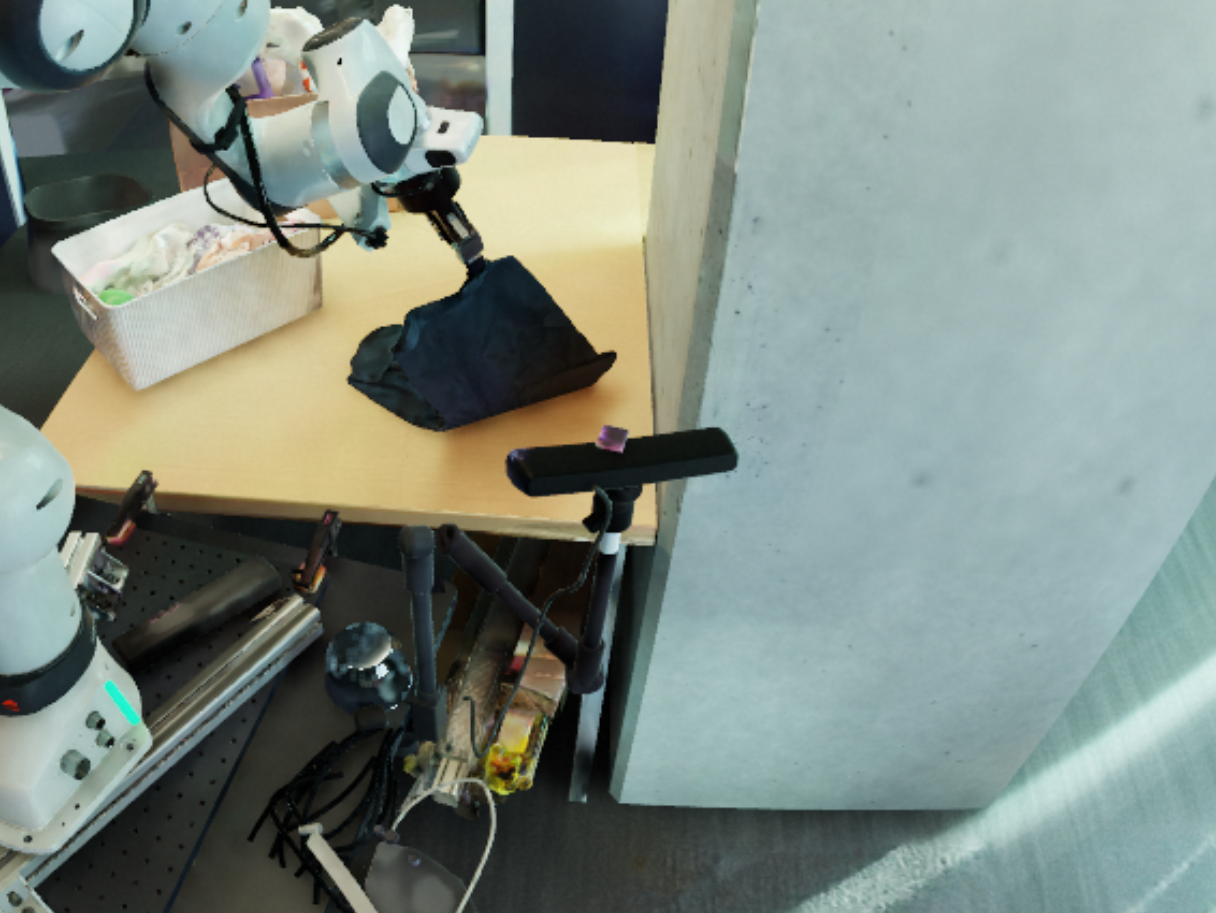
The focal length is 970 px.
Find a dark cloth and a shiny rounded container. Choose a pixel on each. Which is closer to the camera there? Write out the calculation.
Dark cloth: pixel (458, 346), depth: about 120.0 cm
Shiny rounded container: pixel (359, 656), depth: about 94.1 cm
Depths: 94.1 < 120.0
Answer: shiny rounded container
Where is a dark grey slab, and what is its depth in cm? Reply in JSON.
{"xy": [413, 894], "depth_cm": 80.3}
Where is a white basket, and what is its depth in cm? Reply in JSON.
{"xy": [172, 325], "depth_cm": 137.5}
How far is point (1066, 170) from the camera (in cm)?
83.3
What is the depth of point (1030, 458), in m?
1.093
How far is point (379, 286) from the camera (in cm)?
162.8
